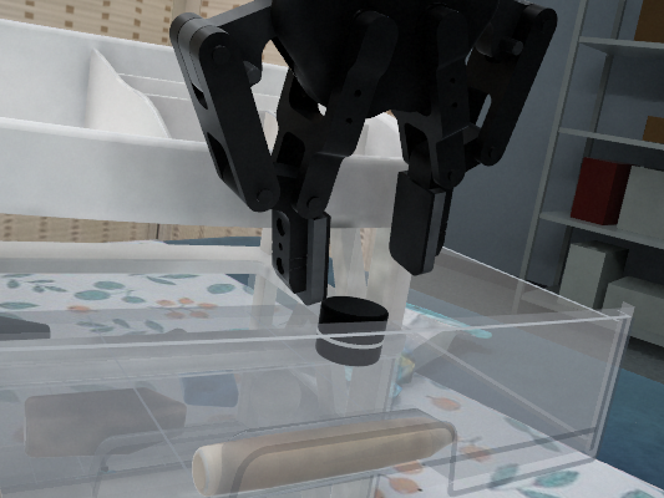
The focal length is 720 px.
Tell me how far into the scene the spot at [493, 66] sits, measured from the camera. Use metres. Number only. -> 0.263
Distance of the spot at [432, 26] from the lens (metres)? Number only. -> 0.222
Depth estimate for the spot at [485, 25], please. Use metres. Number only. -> 0.241
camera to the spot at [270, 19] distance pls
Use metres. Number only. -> 0.207
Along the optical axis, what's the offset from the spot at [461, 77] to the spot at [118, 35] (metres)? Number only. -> 0.923
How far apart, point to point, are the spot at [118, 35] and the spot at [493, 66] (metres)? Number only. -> 1.023
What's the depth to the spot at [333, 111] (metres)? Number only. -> 0.219
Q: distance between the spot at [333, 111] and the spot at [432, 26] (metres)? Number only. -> 0.041
